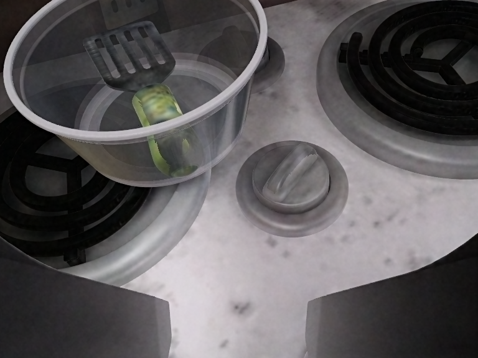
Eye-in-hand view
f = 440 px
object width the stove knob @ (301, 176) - 35 millimetres
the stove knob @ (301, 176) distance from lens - 204 millimetres
